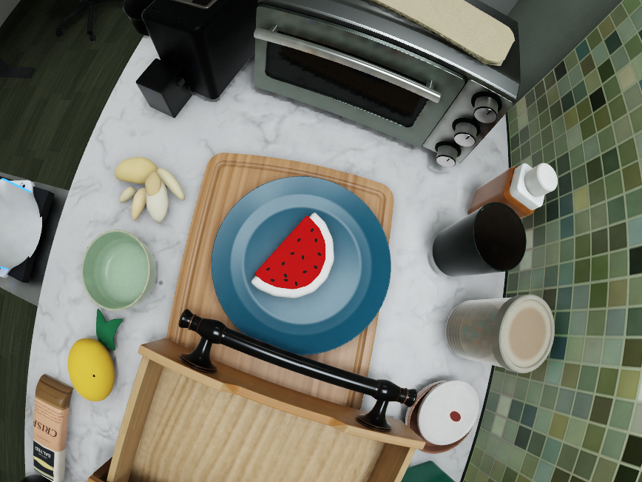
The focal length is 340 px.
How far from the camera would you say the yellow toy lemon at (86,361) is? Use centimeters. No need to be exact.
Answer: 37
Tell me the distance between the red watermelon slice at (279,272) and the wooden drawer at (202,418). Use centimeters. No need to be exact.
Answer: 24
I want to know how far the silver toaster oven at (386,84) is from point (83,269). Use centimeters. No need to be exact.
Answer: 52
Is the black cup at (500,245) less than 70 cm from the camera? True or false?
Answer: True.
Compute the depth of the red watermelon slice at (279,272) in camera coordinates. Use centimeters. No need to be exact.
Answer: 44
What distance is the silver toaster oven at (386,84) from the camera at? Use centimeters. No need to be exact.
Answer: 44
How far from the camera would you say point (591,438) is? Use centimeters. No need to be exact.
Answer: 25
